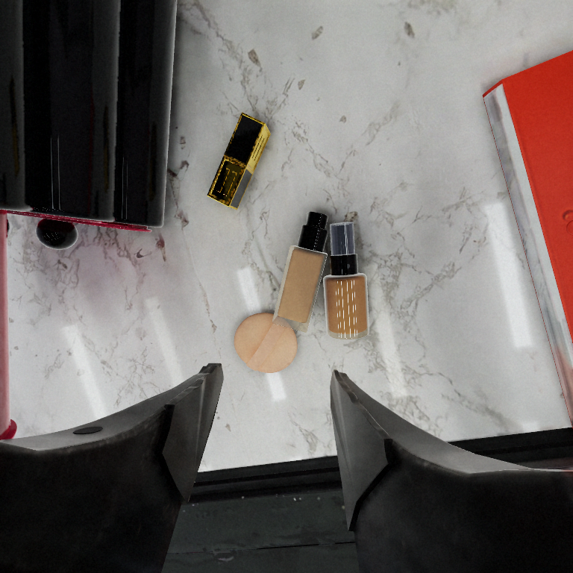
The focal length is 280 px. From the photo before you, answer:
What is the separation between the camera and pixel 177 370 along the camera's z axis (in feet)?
0.994

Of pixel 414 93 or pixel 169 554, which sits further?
pixel 169 554

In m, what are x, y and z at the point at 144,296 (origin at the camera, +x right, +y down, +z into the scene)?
(-0.149, 0.011, 0.297)

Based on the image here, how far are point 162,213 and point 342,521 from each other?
35.7 cm

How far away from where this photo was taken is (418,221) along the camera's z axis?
24.7 cm

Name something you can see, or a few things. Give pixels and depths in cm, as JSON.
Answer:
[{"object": "peach round powder puff", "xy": [269, 354], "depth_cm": 27.4}, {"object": "brown foundation bottle", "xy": [348, 325], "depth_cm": 23.1}]

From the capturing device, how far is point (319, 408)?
0.932 feet

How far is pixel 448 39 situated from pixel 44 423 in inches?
22.33

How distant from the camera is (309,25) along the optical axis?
0.784ft

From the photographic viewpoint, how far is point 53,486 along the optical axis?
46 mm

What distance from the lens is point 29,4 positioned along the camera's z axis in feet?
0.444

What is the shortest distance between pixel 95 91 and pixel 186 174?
0.340 ft

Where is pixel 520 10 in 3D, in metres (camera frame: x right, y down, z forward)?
(0.178, -0.211, 0.215)

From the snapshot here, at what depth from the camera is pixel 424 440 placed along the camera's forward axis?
0.070 m

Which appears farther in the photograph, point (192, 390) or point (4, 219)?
point (4, 219)

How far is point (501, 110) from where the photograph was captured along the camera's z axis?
8.44 inches

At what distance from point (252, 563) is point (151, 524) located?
1.113 feet

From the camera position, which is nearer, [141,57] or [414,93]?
[141,57]
